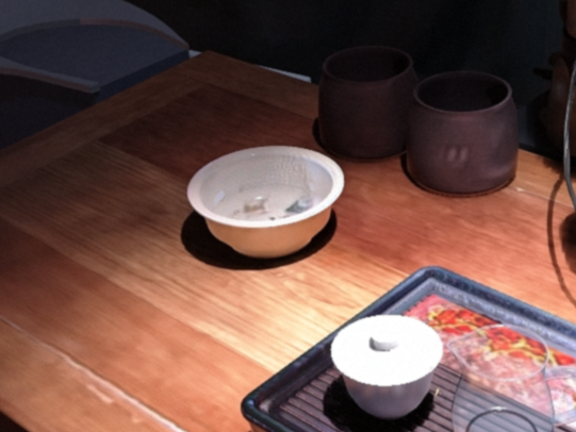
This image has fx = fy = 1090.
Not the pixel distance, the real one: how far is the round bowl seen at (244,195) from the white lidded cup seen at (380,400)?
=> 454 mm
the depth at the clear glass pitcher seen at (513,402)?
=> 797 mm
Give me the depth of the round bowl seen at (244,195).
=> 1254 mm
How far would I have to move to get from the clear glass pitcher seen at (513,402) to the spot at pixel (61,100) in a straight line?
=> 1034 mm
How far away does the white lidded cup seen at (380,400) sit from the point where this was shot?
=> 850 mm
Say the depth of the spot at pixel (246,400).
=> 901 mm
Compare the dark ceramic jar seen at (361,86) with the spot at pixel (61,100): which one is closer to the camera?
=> The dark ceramic jar seen at (361,86)
